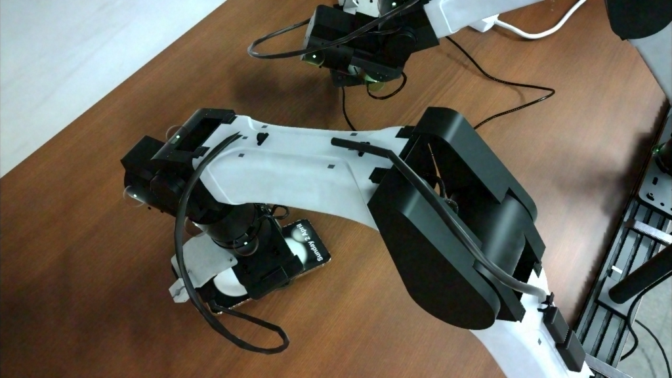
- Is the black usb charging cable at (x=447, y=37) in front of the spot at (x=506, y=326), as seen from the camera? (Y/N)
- N
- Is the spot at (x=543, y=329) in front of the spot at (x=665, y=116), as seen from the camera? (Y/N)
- Y
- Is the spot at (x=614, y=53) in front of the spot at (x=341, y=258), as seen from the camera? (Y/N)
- N
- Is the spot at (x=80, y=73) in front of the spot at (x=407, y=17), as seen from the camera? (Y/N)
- N
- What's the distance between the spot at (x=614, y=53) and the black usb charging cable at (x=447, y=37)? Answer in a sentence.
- A straight line from the spot at (x=614, y=53) to the black usb charging cable at (x=447, y=37) would be 12.8in long.
